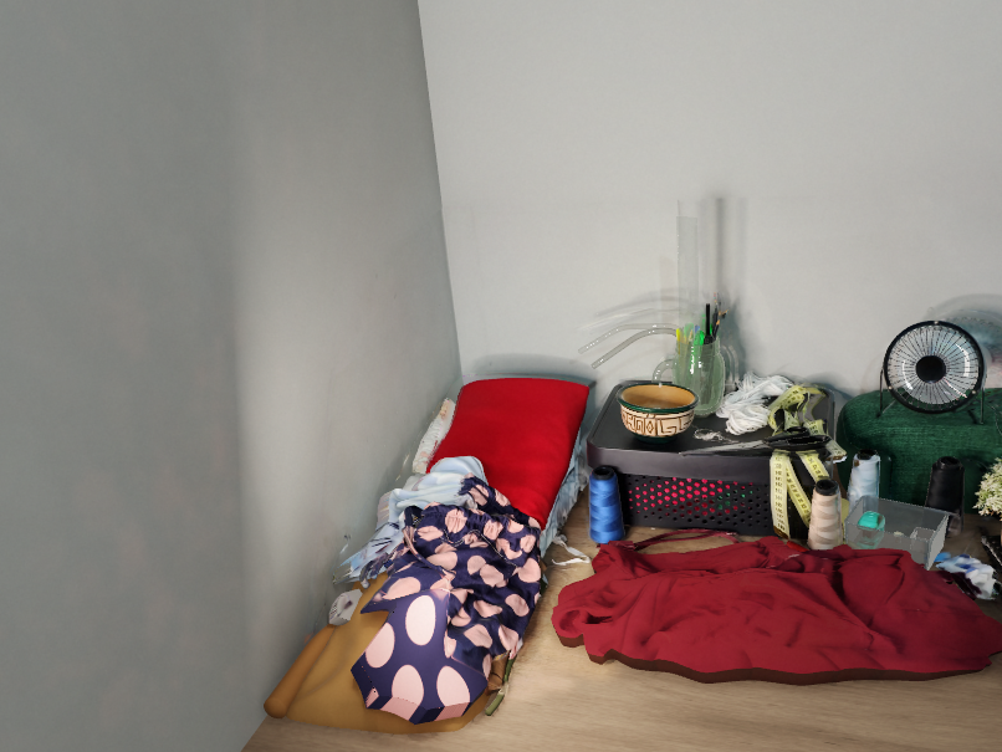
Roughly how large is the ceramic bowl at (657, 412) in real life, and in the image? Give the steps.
True size: about 10.7 cm
Opposite edges: (621, 414), (693, 414)
Apparent size = 693 - 621 = 72 px
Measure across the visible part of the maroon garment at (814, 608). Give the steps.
True size: about 54.0 cm
Opposite edges: (558, 602), (983, 613)
Apparent size = sqrt((983 - 558)^2 + (613 - 602)^2) = 425 px
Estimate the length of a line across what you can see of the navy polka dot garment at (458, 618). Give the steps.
True size: about 22.1 cm
Opposite edges: (374, 558), (512, 657)
Apparent size = sqrt((512 - 374)^2 + (657 - 558)^2) = 170 px
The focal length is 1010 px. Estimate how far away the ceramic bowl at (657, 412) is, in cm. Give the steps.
Distance = focal length * true size / apparent size = 1010 * 10.7 / 72 = 150.1 cm
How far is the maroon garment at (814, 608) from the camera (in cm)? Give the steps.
Distance = focal length * true size / apparent size = 1010 * 54.0 / 425 = 128.3 cm
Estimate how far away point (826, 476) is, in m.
1.423
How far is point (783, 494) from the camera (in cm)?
144.1
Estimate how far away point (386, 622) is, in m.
1.202
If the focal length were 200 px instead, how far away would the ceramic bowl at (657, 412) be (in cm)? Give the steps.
Distance = focal length * true size / apparent size = 200 * 10.7 / 72 = 29.7 cm
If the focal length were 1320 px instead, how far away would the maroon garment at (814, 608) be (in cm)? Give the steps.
Distance = focal length * true size / apparent size = 1320 * 54.0 / 425 = 167.7 cm
